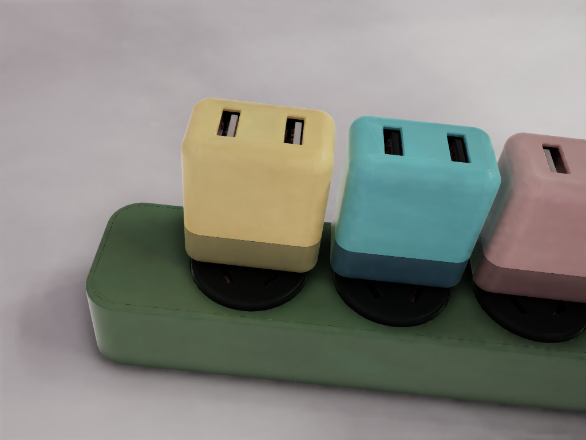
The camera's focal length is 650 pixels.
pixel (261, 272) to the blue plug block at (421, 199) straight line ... 6 centimetres
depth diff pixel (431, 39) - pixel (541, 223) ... 20 centimetres
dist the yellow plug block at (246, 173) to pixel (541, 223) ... 8 centimetres
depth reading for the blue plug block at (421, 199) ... 17 centimetres
